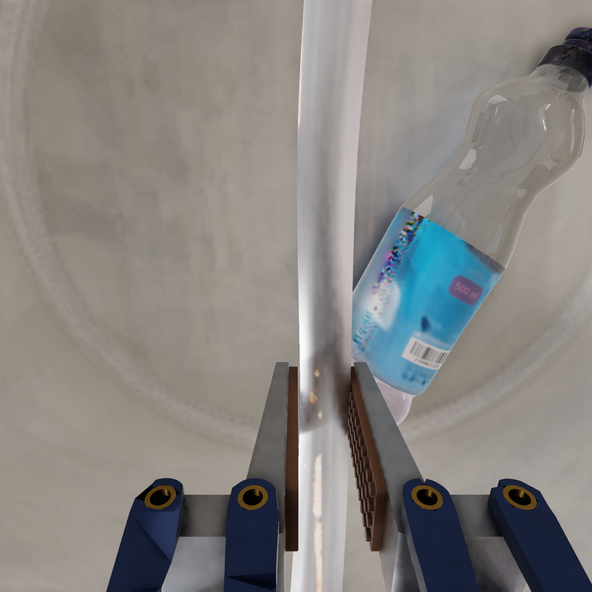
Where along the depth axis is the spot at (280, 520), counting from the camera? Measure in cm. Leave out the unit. 8.1
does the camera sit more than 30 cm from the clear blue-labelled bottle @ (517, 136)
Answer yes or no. No
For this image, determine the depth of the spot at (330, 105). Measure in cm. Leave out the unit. 10.2
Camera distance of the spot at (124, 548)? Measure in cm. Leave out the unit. 7.1
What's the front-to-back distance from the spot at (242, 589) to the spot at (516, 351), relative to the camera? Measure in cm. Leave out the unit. 22.0
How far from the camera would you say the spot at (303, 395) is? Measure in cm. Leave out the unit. 13.0
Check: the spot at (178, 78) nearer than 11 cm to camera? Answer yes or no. No
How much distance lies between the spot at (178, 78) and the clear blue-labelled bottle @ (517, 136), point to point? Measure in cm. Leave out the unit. 17.6
